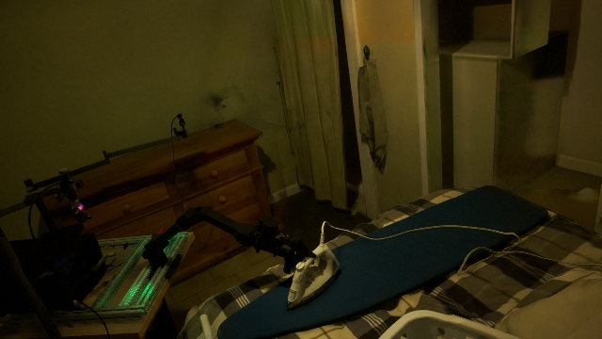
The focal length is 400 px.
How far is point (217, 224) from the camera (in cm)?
143.4
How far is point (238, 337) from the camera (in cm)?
129.0
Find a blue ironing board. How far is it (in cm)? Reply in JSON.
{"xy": [435, 256], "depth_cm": 145.8}
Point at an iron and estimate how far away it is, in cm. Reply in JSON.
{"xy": [305, 284], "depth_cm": 136.9}
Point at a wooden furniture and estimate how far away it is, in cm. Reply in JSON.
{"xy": [222, 169], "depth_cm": 269.5}
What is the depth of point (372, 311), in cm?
137.5
